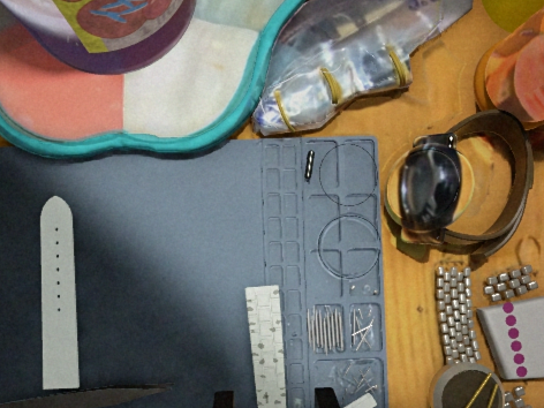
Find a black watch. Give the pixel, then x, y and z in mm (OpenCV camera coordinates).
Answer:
[445,184], at (82, -8, 219)

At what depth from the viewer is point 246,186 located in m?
0.24

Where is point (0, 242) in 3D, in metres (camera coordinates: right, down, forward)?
(-0.143, 0.020, 0.229)

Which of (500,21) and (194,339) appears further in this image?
(500,21)

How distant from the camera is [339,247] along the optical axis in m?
0.24

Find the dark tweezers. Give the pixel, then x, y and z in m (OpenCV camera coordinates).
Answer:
(93, 399), at (-0.091, 0.099, 0.215)

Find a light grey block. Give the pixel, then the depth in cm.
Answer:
(535, 350), 23.1 cm

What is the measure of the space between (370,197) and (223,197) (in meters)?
0.08

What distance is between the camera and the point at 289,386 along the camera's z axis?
22.9cm

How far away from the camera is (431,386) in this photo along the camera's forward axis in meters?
0.23

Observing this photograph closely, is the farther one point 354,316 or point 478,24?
point 478,24

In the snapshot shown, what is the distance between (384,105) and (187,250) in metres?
0.13

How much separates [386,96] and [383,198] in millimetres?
56

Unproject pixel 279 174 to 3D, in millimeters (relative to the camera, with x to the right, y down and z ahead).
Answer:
(4, -15, 244)

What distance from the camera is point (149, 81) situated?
0.769ft

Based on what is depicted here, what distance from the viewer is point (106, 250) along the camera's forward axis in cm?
23.2

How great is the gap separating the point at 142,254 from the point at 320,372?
0.376 ft

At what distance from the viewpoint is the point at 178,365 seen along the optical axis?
0.23 meters

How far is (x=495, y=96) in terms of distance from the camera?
0.24 metres
